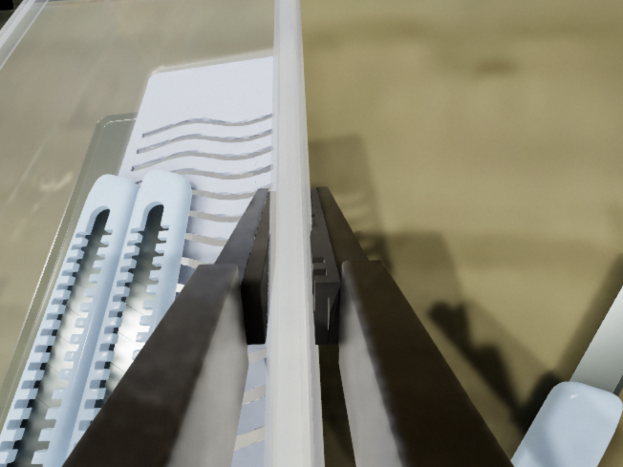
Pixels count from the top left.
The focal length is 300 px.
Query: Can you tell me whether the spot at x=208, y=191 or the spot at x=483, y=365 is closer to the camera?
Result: spot at x=208, y=191
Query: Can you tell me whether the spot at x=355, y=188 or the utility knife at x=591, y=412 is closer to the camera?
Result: utility knife at x=591, y=412
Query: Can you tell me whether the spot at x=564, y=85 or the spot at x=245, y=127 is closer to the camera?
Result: spot at x=245, y=127
